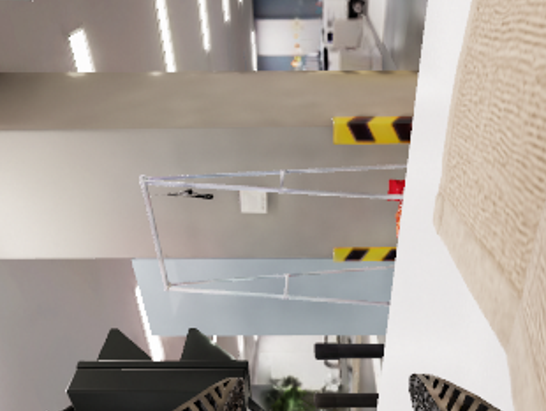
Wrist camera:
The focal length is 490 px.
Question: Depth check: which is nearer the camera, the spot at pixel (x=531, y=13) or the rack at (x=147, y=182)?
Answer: The spot at pixel (x=531, y=13).

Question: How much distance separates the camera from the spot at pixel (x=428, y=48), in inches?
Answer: Roughly 15.3 inches.

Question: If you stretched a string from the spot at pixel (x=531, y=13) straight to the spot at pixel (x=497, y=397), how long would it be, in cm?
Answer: Roughly 19.6 centimeters.

